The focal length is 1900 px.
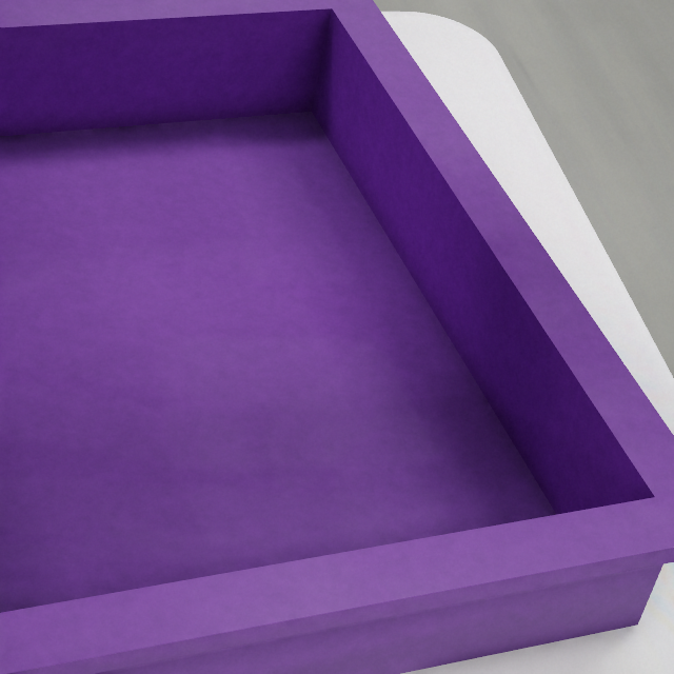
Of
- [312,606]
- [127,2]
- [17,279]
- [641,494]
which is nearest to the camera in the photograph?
[312,606]

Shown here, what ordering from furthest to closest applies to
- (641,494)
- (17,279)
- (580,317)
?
(17,279) → (580,317) → (641,494)

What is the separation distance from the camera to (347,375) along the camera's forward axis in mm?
739

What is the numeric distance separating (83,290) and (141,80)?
119 mm

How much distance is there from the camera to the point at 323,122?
0.860 m

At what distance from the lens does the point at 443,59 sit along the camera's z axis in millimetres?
933

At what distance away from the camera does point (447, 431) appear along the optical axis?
72.5 centimetres

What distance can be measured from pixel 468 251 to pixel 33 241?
0.175m

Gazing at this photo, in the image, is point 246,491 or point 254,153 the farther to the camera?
point 254,153

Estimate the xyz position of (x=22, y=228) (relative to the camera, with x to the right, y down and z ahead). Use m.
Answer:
(-0.128, -0.044, 0.772)

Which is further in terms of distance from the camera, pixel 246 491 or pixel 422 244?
pixel 422 244

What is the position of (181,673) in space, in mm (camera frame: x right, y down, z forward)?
(-48, 104, 591)

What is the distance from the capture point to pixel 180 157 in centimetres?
82.7

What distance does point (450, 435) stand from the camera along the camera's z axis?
72.4cm

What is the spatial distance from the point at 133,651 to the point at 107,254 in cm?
25.4

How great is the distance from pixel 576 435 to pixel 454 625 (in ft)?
0.302

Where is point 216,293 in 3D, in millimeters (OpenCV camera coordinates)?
(-48, -18, 763)

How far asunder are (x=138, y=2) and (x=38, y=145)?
0.075 metres

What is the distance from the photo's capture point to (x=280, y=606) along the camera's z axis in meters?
0.572

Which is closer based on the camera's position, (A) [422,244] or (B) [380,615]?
(B) [380,615]

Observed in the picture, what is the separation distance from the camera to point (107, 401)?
70.5 cm

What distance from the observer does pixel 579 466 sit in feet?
2.234

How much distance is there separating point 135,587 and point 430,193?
0.714 feet
